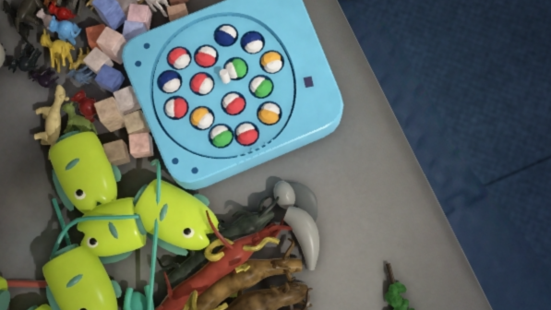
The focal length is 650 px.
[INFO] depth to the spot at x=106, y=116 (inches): 23.9
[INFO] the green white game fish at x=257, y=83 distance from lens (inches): 24.3
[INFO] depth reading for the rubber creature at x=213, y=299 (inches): 23.0
